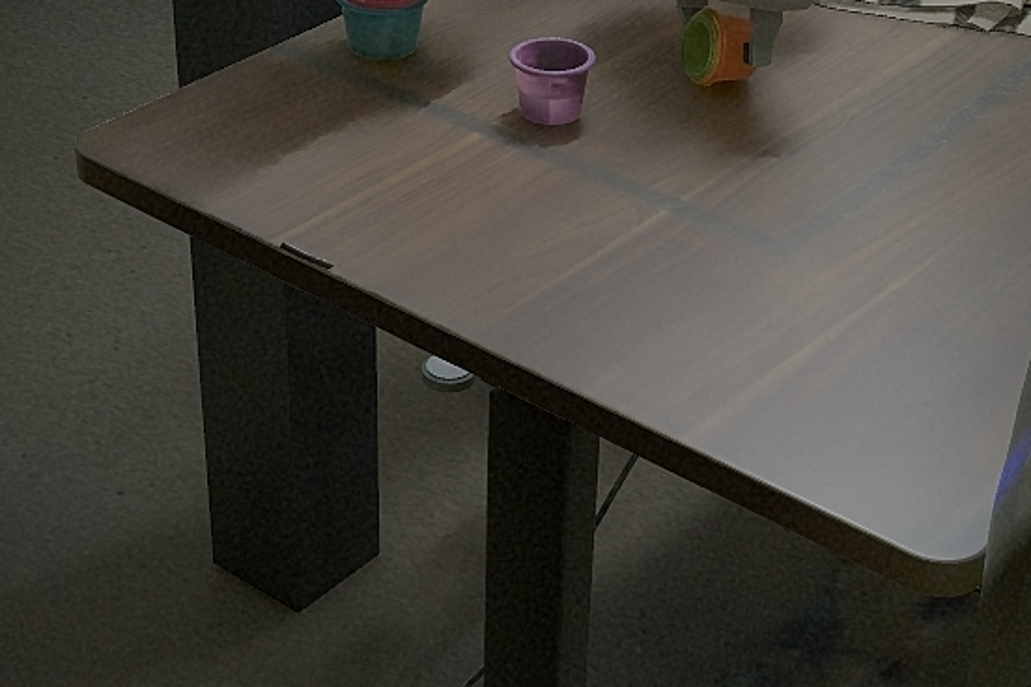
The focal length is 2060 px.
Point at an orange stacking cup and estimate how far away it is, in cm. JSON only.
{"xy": [734, 68], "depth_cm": 159.5}
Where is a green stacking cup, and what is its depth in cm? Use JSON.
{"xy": [697, 51], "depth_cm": 162.5}
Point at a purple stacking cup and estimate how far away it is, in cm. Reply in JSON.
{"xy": [561, 86], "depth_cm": 153.1}
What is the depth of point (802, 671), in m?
2.329
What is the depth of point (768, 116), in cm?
157.6
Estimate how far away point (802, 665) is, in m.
2.337
